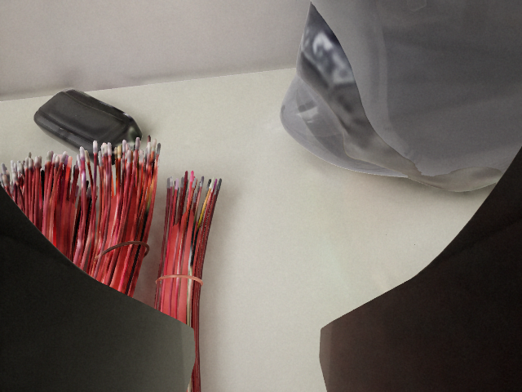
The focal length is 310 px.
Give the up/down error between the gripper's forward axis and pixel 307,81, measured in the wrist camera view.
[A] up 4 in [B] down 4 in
A
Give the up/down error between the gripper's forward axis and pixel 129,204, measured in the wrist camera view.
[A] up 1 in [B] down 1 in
A
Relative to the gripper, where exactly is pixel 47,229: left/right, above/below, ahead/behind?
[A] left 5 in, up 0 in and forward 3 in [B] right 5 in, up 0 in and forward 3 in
A
